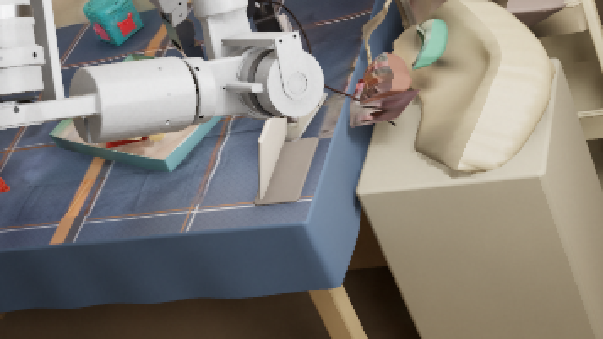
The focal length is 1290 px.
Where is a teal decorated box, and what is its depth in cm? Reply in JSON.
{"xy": [119, 27], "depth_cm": 245.8}
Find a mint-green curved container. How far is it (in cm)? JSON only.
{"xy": [438, 32], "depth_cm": 197.6}
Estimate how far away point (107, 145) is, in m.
2.167
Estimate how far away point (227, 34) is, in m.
1.697
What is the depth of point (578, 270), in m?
1.896
